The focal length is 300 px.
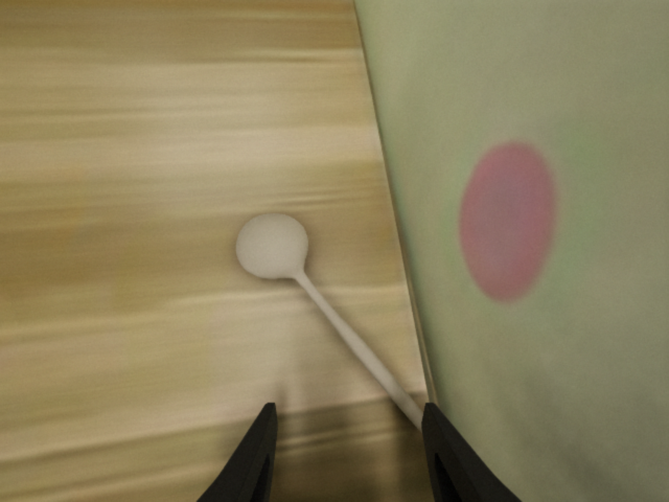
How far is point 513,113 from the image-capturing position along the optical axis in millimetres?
88

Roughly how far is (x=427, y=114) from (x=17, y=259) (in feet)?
0.74

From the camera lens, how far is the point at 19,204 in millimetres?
172

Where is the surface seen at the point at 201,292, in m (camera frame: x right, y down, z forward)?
(-0.074, 0.023, 0.169)

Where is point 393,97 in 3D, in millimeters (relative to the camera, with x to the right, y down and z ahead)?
(34, -89, 177)

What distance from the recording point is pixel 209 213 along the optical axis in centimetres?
18.2

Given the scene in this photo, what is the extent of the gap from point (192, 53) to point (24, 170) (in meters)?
0.13

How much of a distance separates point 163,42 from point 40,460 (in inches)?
10.01

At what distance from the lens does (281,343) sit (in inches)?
6.53

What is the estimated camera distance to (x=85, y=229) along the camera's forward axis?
0.563 ft

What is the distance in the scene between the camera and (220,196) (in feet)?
0.61

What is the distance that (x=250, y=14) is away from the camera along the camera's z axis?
0.23m

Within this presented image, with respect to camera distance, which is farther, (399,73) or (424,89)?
(399,73)

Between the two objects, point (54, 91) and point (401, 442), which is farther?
point (54, 91)

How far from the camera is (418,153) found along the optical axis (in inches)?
5.99

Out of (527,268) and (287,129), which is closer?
(527,268)

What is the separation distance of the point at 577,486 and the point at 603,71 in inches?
4.06
